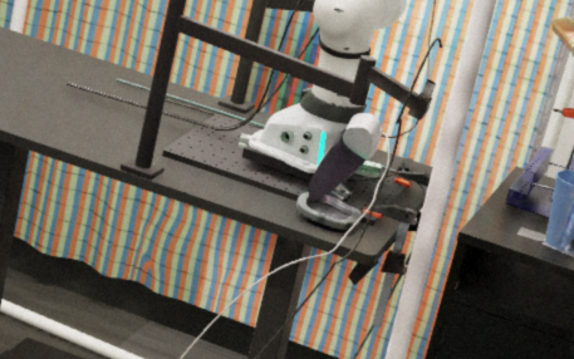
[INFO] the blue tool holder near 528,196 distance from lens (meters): 3.52
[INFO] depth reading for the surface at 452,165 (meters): 2.81
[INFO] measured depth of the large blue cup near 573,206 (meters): 3.23
